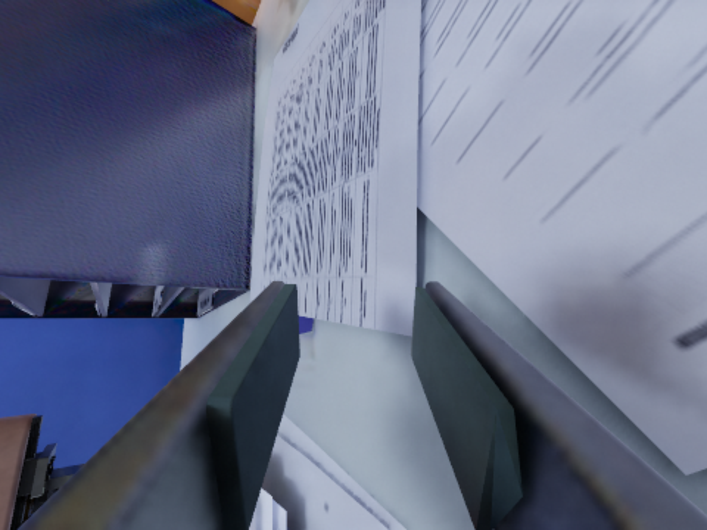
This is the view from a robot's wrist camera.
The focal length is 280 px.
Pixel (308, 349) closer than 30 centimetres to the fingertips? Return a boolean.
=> True
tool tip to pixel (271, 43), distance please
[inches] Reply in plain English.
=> Measured from the fingertips, pixel (271, 43) is 15.8 inches away.
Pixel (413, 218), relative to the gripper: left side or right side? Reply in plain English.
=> In this image, pixel (413, 218) sits on the gripper's right.
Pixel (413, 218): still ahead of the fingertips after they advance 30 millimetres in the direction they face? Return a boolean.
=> True
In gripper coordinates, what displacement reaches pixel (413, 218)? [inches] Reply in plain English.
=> In the gripper's own frame, the offset from the fingertips to pixel (413, 218) is 1.0 inches right, 0.9 inches up and 2.1 inches forward.
